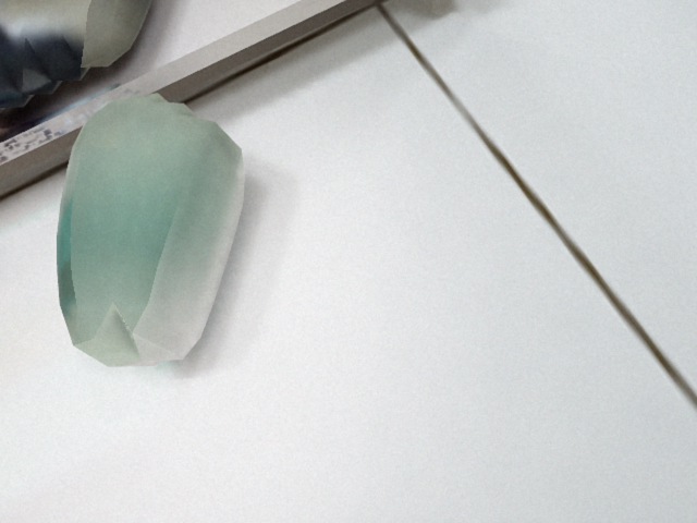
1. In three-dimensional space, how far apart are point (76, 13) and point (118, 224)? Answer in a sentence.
The distance separating point (76, 13) and point (118, 224) is roughly 0.127 meters.
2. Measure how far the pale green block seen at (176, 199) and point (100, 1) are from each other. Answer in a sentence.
The actual distance between the pale green block seen at (176, 199) and point (100, 1) is close to 0.126 meters.
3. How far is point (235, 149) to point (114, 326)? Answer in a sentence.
From point (235, 149) to point (114, 326) it is 0.124 meters.
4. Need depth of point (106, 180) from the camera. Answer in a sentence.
Point (106, 180) appears at a camera distance of 0.293 meters.
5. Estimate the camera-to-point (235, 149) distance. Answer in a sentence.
Looking through the camera, point (235, 149) is about 0.342 meters away.
